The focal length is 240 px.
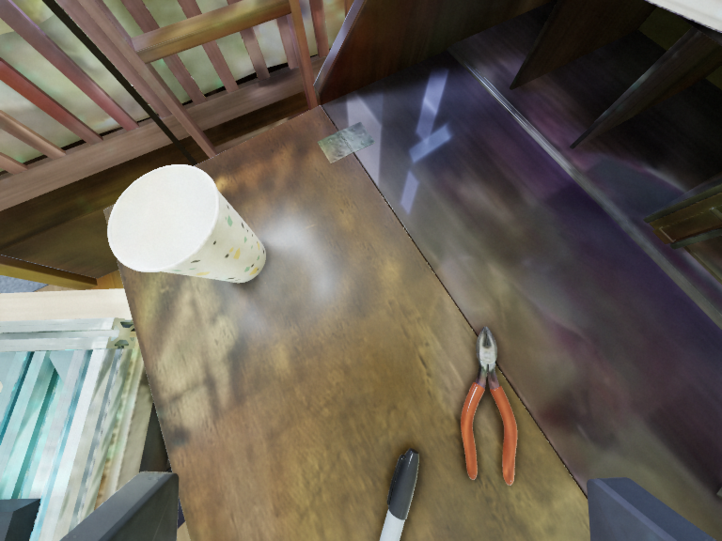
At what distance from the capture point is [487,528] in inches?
8.20

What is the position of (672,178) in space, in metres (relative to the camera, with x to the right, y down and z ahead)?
(0.379, -0.112, 0.292)

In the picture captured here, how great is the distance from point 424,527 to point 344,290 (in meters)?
0.225

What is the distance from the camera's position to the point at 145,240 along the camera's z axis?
0.206 m

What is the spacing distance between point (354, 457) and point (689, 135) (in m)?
0.562

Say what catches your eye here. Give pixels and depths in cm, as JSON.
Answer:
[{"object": "paper cup", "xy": [212, 242], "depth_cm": 18.5}, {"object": "red pliers", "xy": [470, 405], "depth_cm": 22.6}]

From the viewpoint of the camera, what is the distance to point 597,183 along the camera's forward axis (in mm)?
293

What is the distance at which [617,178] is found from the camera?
29.4 centimetres

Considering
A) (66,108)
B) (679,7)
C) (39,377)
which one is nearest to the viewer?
(679,7)

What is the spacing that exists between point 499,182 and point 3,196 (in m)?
1.245

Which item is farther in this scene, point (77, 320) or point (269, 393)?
point (77, 320)

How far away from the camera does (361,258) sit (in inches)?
11.09

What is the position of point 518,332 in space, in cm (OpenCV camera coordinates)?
(16.5, 6.4, 25.1)

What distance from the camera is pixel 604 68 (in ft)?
1.141

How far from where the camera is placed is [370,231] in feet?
0.952

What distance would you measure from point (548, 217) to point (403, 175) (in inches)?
7.13

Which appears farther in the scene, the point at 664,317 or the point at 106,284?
the point at 106,284

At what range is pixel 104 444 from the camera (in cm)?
28.3
